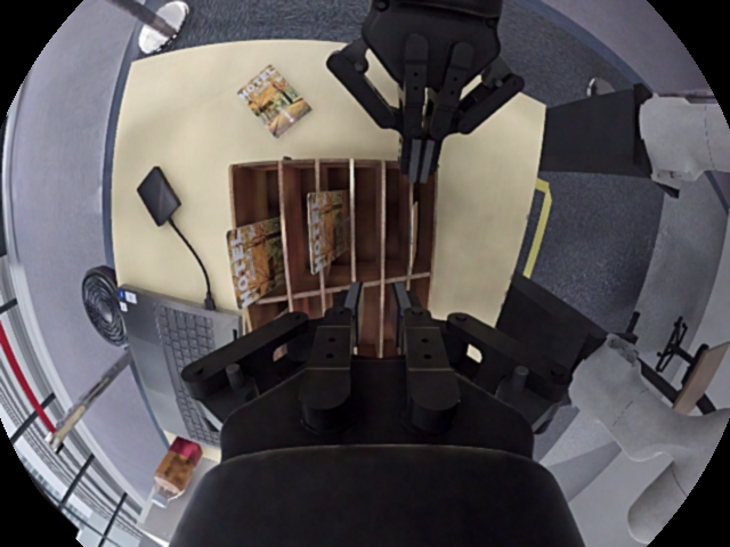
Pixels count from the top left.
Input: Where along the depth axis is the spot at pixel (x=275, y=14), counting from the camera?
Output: 717mm.
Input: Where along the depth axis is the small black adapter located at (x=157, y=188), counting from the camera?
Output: 267mm.
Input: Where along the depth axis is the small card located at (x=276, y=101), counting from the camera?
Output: 254mm.
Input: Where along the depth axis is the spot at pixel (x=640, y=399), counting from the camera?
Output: 244mm.
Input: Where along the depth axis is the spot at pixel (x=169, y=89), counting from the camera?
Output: 233mm.
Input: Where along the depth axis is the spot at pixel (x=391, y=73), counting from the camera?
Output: 126mm.
